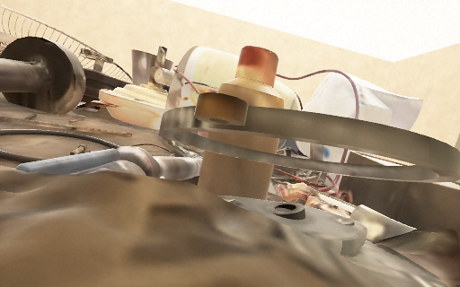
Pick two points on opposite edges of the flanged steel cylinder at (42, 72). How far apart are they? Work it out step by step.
Real size ≈ 8.9 cm
Endpoints: (33, 108), (51, 40)
Apparent size = sqrt((51 - 33)^2 + (108 - 40)^2) = 70 px
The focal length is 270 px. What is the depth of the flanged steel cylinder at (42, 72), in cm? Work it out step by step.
Distance from the camera = focal length * real size / apparent size = 270 * 8.9 / 70 = 34.3 cm
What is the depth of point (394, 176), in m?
0.098
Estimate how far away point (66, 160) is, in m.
0.085
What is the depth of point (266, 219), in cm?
6.7
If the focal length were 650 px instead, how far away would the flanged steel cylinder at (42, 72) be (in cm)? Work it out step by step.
Distance from the camera = focal length * real size / apparent size = 650 * 8.9 / 70 = 82.6 cm
